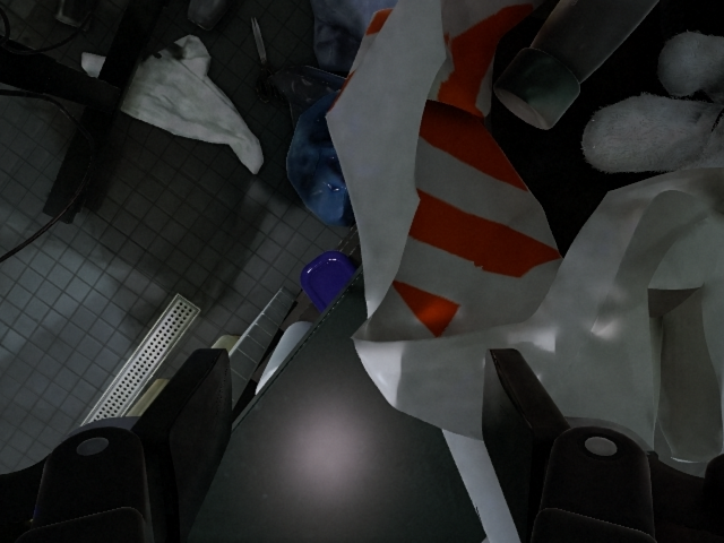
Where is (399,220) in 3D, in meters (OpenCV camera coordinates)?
(0.015, -0.020, 0.212)

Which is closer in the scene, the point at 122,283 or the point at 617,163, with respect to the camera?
the point at 617,163

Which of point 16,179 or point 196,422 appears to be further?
point 16,179

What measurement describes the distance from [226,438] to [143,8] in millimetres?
1279

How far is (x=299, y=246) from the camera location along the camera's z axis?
1317 millimetres

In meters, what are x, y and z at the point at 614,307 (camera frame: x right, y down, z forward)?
(0.074, 0.010, 0.161)

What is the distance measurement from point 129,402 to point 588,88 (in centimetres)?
135.1

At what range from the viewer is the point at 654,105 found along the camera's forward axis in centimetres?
26.4

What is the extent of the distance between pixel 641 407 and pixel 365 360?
9.6cm

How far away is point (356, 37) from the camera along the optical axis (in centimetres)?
121.8

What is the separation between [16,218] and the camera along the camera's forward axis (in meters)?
1.304

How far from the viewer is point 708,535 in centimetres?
6.8

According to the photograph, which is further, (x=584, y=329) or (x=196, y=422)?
(x=584, y=329)

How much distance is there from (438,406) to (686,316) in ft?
0.298

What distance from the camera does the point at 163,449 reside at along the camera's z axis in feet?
0.281

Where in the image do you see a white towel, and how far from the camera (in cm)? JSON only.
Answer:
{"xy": [175, 78], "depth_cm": 124.3}

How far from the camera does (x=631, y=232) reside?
157 mm

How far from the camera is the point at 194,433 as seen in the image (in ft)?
0.313
